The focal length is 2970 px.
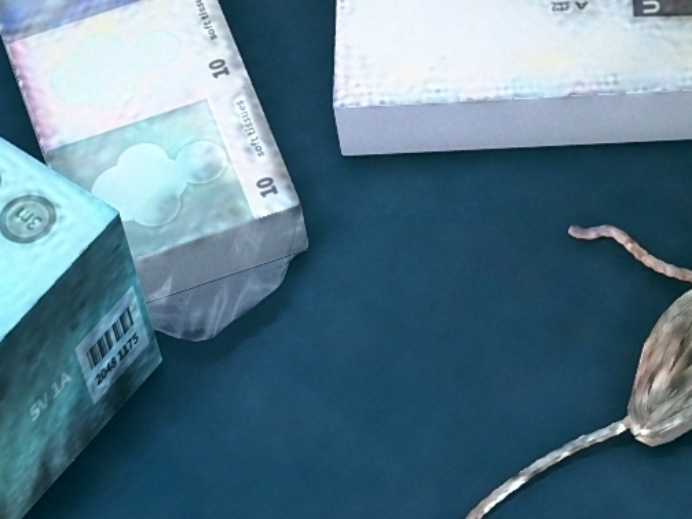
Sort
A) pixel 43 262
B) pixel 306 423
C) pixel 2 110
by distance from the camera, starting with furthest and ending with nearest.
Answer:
pixel 2 110
pixel 306 423
pixel 43 262

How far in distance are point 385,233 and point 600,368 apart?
0.311 feet

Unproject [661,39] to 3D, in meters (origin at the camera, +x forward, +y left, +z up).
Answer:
(1.052, -0.111, 0.078)

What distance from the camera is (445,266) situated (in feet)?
3.43

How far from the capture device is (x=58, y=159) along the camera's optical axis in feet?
3.45

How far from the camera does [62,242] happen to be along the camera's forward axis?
3.130ft

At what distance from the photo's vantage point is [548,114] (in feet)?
3.46

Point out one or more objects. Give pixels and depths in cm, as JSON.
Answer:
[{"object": "short beige cord", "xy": [626, 240], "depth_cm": 103.7}]

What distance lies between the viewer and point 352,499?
1000mm

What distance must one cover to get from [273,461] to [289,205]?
9.0 cm

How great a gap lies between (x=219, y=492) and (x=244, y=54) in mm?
185

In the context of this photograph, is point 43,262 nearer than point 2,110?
Yes

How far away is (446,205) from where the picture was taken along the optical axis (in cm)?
106.1

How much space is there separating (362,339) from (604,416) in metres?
0.09

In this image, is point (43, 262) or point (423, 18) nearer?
point (43, 262)

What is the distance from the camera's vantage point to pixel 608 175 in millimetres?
1061

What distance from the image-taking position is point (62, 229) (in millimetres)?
957

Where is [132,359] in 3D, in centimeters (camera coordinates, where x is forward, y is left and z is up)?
(101.7, 7.3, -3.4)
